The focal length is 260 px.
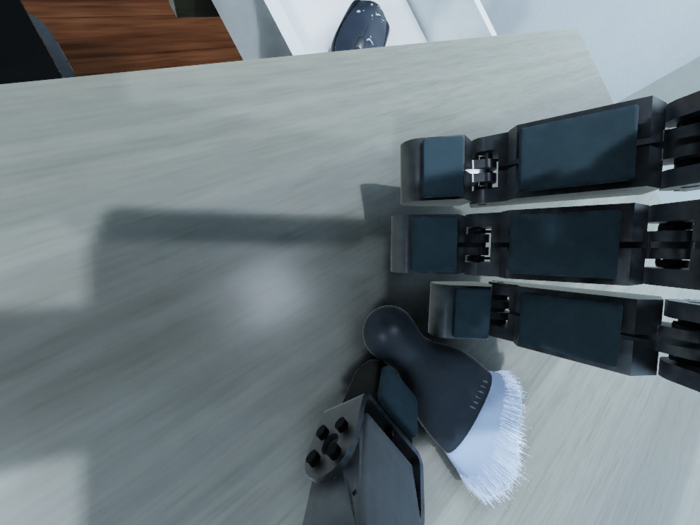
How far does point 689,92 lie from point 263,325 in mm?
1088

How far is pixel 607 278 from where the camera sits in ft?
0.278

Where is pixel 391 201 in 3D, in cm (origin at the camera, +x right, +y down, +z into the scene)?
(2.3, -3.4, 14.3)

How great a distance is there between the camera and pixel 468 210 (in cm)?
16.6

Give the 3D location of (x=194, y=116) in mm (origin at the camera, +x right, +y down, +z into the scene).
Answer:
(-66, -62, 111)

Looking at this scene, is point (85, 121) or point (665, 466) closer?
point (85, 121)

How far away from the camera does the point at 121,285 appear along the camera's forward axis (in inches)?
3.58

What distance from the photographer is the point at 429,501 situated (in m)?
0.121

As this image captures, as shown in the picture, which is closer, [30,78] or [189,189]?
[189,189]

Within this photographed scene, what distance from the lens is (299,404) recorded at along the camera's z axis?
106 millimetres

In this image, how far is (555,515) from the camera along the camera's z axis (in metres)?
0.149

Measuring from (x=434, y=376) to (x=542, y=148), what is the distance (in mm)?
97

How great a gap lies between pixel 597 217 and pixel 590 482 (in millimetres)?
192

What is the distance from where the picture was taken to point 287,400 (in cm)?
10.5

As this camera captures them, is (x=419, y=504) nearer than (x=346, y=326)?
Yes

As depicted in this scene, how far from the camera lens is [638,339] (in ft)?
0.290

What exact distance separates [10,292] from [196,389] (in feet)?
0.206

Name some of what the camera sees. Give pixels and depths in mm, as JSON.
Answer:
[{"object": "brush", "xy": [474, 420], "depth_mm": 119}]
